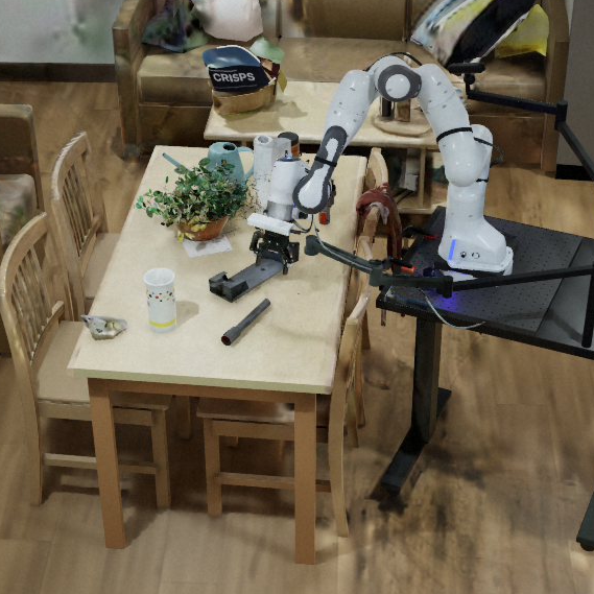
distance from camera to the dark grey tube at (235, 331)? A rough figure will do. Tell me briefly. Maybe 14ft.
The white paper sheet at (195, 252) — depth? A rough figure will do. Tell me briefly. About 15ft.
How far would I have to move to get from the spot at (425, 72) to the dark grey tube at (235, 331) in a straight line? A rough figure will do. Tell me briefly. Straight line: 3ft.
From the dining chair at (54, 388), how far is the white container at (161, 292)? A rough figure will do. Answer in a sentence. The distance is about 2ft.
